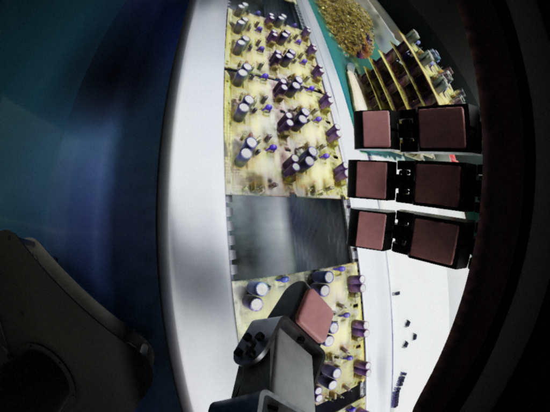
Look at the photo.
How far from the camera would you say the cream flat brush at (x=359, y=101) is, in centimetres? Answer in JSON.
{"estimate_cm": 32.2}

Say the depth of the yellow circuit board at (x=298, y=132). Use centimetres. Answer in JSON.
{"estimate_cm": 26.5}

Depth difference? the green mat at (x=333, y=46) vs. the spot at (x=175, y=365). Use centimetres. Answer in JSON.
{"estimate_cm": 21.1}

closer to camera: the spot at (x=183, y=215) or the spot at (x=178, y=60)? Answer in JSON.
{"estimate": "spot at (x=183, y=215)"}

